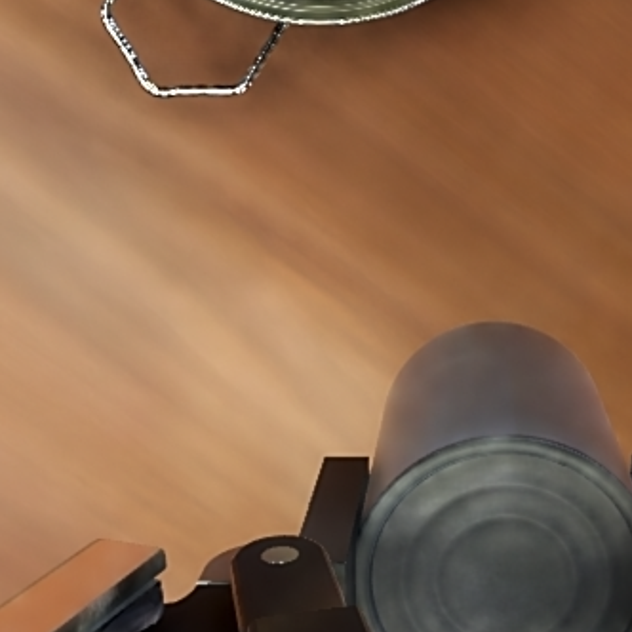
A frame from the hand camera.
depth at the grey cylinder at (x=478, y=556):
15.5 cm
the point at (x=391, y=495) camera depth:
15.3 cm
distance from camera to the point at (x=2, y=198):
28.3 cm
